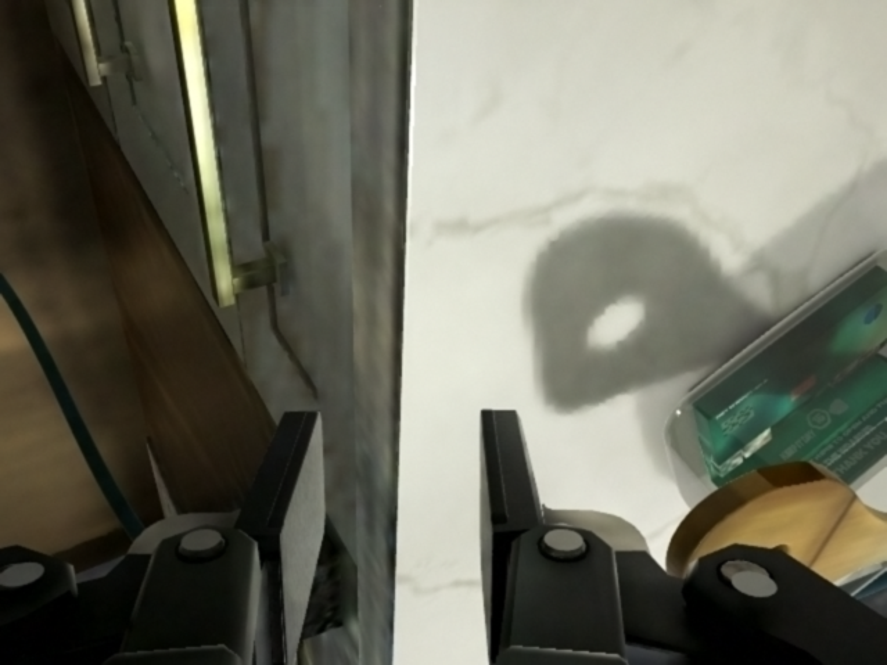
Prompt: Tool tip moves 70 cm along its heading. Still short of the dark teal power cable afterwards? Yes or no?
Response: no

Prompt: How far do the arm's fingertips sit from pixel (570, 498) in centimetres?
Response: The fingertips are 20.2 cm from pixel (570, 498).

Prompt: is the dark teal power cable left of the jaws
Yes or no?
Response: yes

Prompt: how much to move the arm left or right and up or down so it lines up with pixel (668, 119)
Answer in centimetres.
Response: Go 6.6 cm right and 4.5 cm up.

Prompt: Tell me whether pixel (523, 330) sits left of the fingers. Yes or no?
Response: no

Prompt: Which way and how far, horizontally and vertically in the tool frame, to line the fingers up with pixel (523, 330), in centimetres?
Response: Move the gripper 3.0 cm right and 1.6 cm down.

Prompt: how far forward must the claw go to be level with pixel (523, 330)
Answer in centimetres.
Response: Approximately 11.5 cm.

